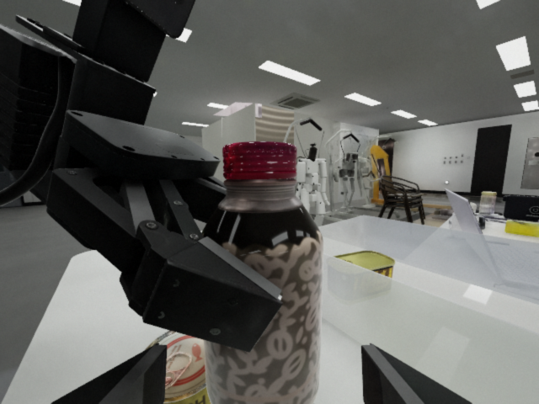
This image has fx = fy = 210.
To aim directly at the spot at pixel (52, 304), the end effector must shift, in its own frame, down.
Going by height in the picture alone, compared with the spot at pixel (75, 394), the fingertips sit higher.
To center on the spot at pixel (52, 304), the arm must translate left.
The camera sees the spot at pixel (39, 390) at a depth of 18.8 cm.
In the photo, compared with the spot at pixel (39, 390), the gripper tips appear higher.
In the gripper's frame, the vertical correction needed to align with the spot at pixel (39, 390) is 7.6 cm down.
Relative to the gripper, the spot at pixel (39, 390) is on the left.
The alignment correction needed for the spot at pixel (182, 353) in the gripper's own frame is 7.7 cm to the left and 4.3 cm down.
